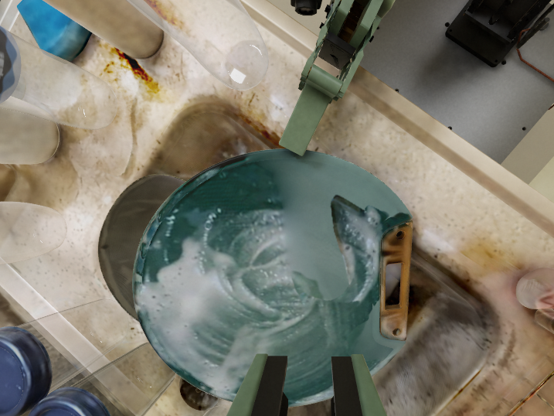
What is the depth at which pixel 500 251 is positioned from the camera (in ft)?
0.727

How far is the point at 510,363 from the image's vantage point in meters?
0.220

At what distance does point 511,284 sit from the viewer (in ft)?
0.718

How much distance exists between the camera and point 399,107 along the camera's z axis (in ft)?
0.806

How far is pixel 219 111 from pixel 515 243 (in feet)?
1.194

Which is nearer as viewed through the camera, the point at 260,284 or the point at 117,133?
the point at 260,284

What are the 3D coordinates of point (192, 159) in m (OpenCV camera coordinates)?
(-0.120, -0.071, 0.399)

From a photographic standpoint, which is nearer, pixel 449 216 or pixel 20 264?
pixel 449 216

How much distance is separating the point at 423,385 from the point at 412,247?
7.45 inches

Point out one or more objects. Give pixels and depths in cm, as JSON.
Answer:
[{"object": "clear water bottle", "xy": [66, 89], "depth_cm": 29.9}, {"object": "clear jar", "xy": [67, 341], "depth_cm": 29.6}]

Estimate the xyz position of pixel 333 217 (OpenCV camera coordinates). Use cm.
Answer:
(5.9, 1.0, 24.0)

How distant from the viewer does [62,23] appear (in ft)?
1.144

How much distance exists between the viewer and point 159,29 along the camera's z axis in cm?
32.2

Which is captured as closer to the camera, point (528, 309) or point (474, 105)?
point (528, 309)

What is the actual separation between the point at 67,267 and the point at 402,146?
1.538 feet

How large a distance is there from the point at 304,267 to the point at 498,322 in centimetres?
21.4

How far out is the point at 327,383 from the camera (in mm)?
296

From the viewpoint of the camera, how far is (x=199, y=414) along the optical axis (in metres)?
0.338
